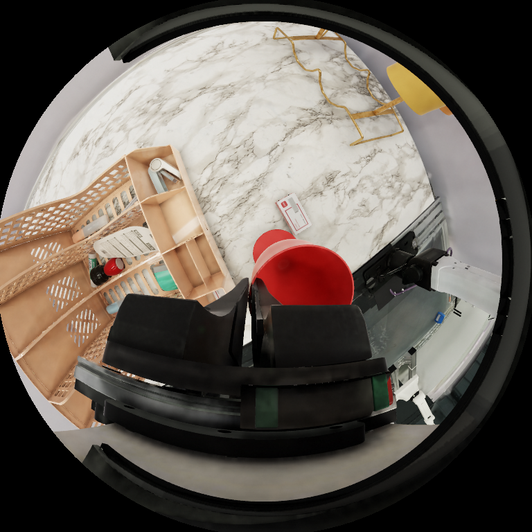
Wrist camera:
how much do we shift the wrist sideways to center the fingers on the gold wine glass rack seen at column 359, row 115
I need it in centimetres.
Maybe 18.6 centimeters right.
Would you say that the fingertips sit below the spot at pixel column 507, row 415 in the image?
No.
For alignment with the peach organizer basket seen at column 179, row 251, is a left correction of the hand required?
Yes.
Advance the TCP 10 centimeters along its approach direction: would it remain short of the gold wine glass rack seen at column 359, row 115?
Yes.
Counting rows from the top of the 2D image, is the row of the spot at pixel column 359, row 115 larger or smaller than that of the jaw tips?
The row number is smaller for the spot at pixel column 359, row 115.
